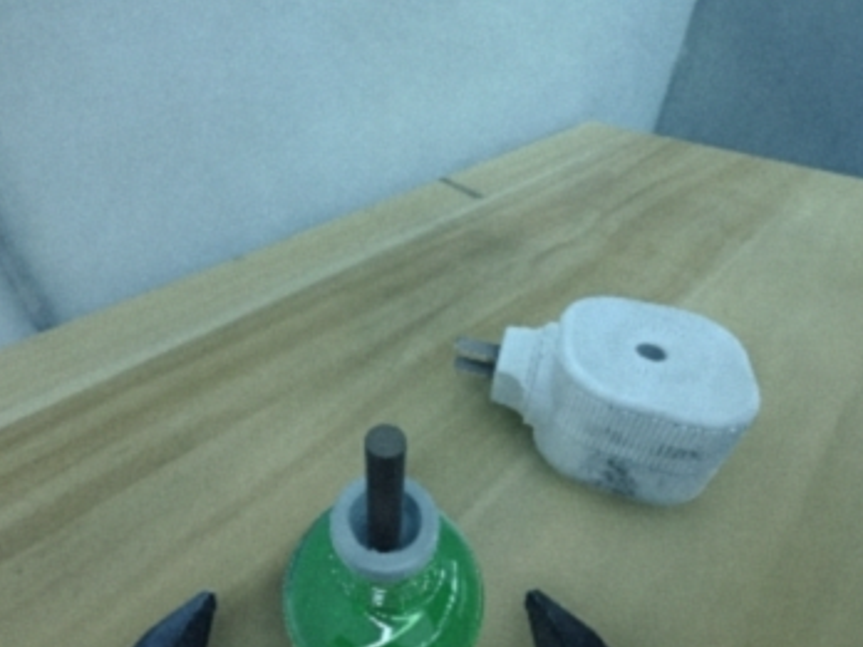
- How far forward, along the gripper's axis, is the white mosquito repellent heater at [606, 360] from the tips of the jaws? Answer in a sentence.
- Ignoring sideways offset, the white mosquito repellent heater at [606, 360] is ahead of the fingertips along the tool axis by 2 inches.
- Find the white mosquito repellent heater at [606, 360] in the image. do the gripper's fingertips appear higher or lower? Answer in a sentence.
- The gripper's fingertips are lower in the image.
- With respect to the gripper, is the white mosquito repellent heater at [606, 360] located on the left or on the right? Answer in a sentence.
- From the hand's current position, the white mosquito repellent heater at [606, 360] is to the right.
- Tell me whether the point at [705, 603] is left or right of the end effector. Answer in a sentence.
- For alignment with the point at [705, 603], the direction of travel is right.
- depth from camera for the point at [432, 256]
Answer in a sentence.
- By my estimate, the point at [432, 256] is 11 inches from the camera.
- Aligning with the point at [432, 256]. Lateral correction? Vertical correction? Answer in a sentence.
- You point straight at the point at [432, 256] after moving 1 inch to the right and 2 inches up.
